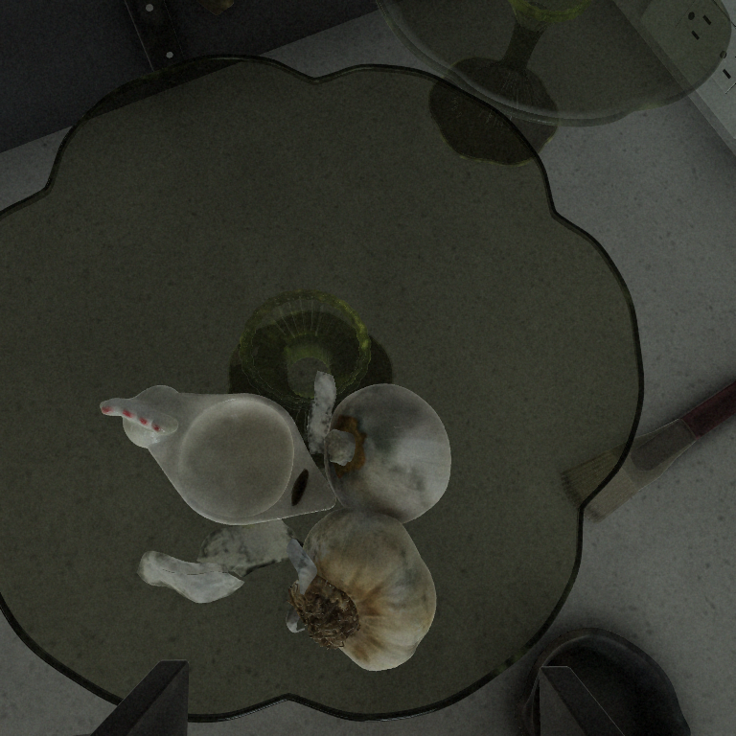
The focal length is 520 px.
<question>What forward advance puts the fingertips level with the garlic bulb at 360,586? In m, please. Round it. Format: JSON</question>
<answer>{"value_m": 0.03}</answer>
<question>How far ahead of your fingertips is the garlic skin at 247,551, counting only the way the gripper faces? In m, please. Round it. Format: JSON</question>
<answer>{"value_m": 0.07}</answer>
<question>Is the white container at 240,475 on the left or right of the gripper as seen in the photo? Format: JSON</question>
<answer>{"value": "left"}</answer>
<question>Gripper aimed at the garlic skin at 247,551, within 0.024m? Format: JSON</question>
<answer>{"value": false}</answer>
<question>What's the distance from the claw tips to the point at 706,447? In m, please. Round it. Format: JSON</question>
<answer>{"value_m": 0.32}</answer>
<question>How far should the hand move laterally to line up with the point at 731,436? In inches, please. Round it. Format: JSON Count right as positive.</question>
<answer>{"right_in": 10}</answer>
